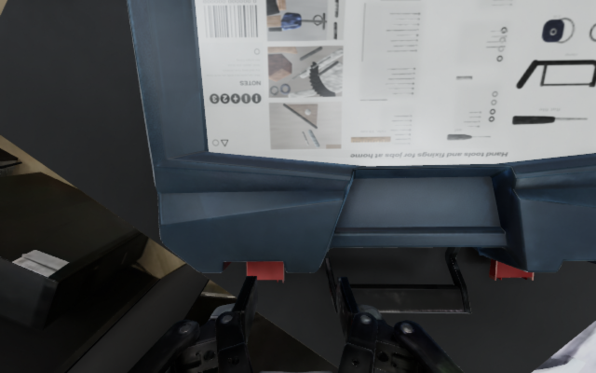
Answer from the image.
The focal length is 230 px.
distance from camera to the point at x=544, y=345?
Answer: 27.8 centimetres
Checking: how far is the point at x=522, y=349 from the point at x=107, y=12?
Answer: 57.7 centimetres
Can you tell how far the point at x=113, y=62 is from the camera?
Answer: 22.3 centimetres
